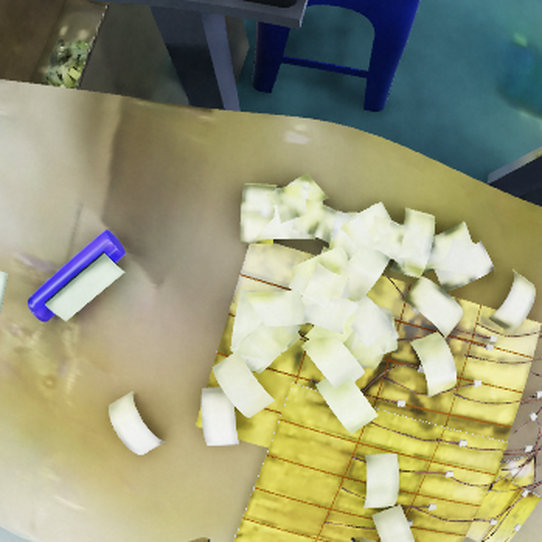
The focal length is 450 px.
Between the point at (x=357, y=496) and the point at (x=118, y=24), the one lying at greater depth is the point at (x=118, y=24).
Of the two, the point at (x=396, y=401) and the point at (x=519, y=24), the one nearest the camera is the point at (x=396, y=401).
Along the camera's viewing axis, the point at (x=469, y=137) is 105.4 centimetres out.
